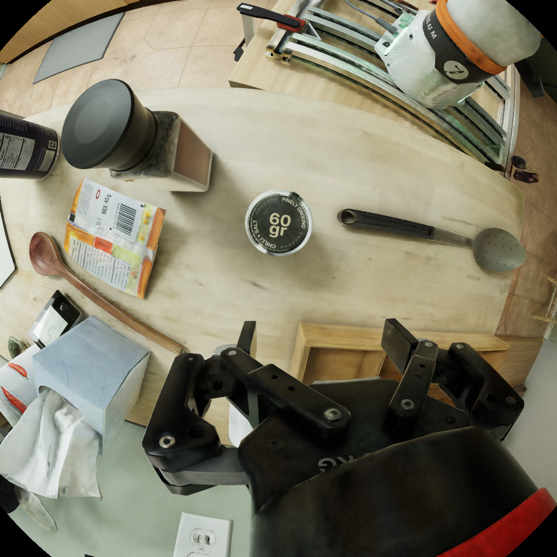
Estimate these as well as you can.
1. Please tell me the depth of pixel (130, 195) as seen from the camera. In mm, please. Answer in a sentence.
Pixel (130, 195) sits about 256mm away.
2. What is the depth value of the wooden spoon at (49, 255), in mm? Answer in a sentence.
The depth is 262mm.
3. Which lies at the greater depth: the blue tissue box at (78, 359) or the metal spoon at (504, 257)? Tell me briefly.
The metal spoon, I'd say.
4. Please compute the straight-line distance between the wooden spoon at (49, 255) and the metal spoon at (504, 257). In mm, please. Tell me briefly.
Somewhere around 693mm.
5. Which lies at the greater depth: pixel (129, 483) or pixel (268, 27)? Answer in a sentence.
That's pixel (268, 27).
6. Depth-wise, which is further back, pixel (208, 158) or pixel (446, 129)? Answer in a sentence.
Pixel (446, 129) is further away.
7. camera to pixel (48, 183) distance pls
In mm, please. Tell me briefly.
Somewhere near 240mm.
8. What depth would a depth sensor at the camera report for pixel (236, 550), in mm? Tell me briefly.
173mm, roughly.
